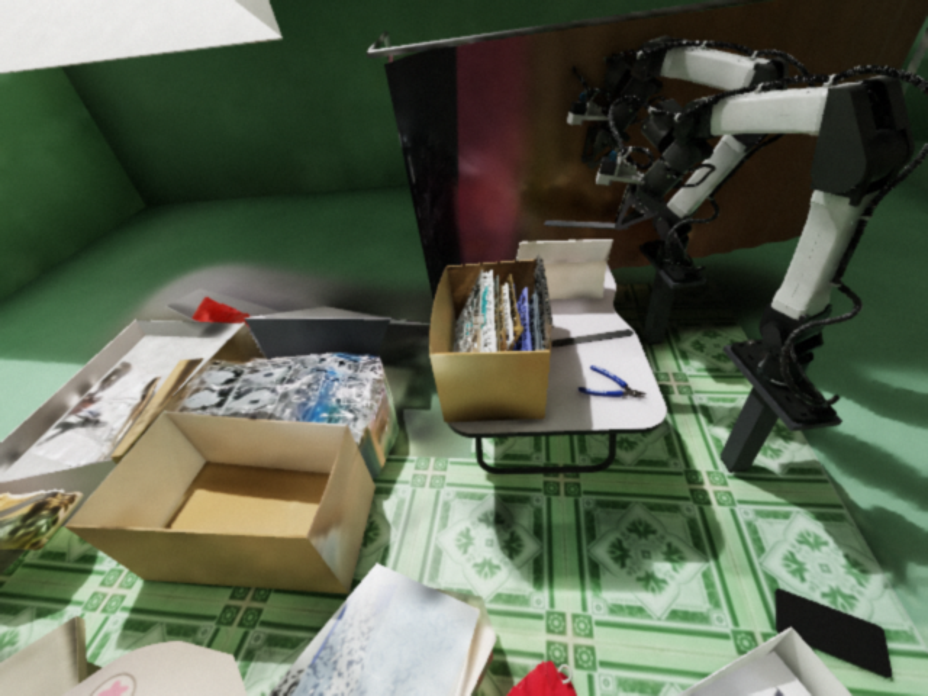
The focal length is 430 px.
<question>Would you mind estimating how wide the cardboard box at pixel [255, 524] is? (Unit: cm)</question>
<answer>33.2</answer>
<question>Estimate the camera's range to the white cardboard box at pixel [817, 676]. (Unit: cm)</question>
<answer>60.8</answer>
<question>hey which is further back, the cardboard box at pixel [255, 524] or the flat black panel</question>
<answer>cardboard box</answer>
